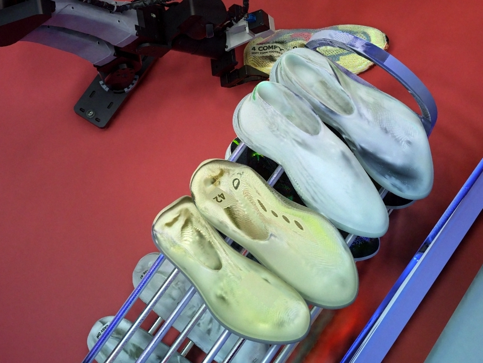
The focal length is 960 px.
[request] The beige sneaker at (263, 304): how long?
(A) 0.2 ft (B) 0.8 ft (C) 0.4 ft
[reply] B
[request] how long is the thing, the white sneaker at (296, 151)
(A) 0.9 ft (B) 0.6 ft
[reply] A
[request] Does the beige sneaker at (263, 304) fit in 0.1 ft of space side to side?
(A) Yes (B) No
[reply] B
